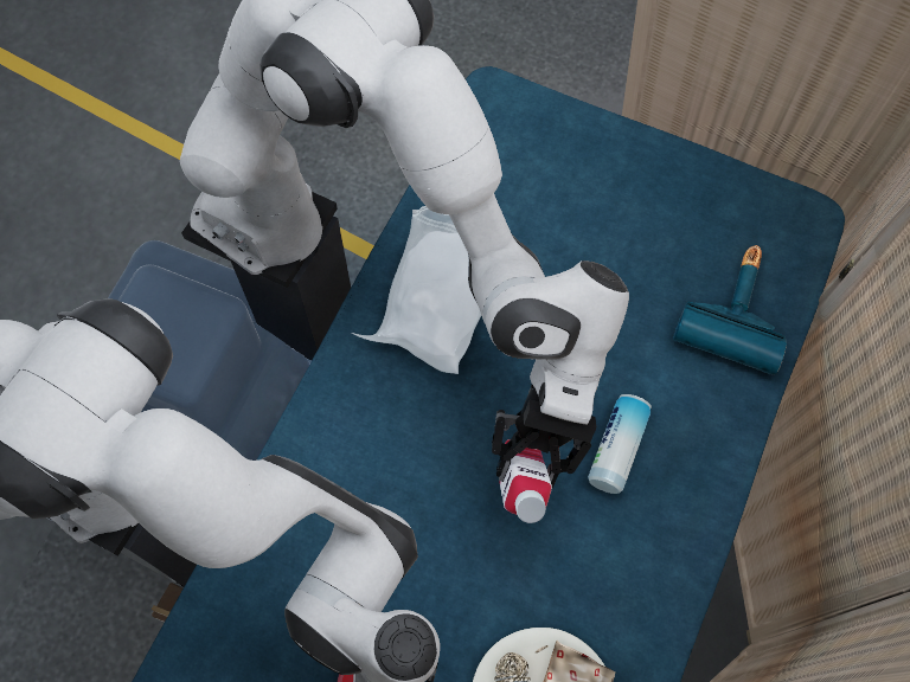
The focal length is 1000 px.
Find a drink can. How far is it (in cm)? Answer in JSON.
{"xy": [614, 470], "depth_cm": 150.8}
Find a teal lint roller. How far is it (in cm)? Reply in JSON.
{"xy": [711, 325], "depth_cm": 160.0}
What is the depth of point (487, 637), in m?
1.466
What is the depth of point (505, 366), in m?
1.630
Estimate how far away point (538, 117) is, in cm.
181.5
